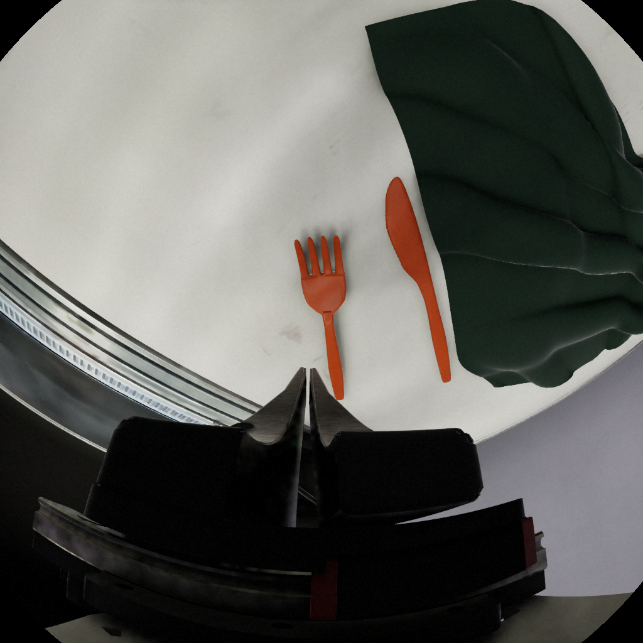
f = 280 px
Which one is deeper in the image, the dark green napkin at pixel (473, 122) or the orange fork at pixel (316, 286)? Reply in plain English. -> Of the orange fork at pixel (316, 286) and the dark green napkin at pixel (473, 122), the one farther from the camera is the orange fork.
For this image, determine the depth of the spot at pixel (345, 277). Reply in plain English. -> The distance between the camera and the spot at pixel (345, 277) comes out to 6.9 in.
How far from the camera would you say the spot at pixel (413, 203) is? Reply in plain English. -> From where the picture was taken, the spot at pixel (413, 203) is about 5.5 in away.
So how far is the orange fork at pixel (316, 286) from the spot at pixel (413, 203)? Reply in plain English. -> distance from the orange fork at pixel (316, 286) to the spot at pixel (413, 203) is roughly 3.0 in
